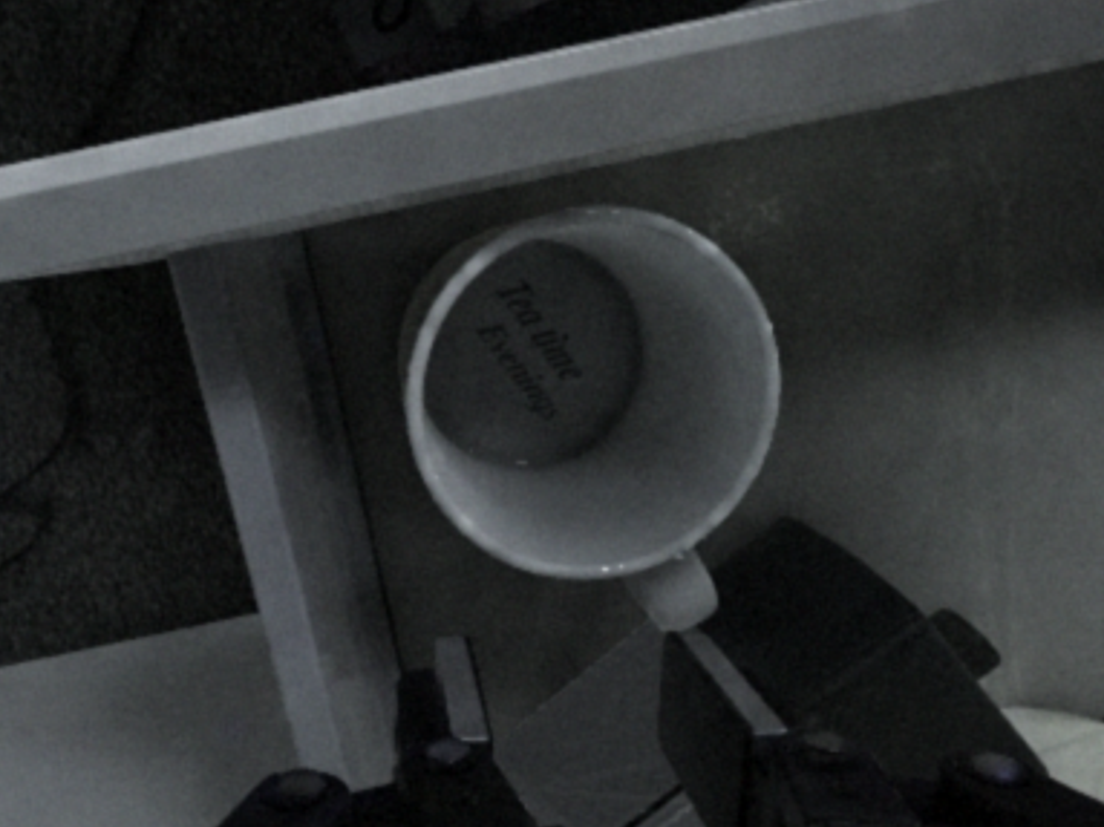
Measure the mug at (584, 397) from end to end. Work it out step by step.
Real size ~ 9.5 cm
Edge pixels: (400, 337), (763, 456)
Size in the image = sqrt((763 - 400)**2 + (456 - 337)**2) = 382 px
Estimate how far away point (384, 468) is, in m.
0.331
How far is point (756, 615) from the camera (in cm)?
30.4
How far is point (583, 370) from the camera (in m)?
0.318
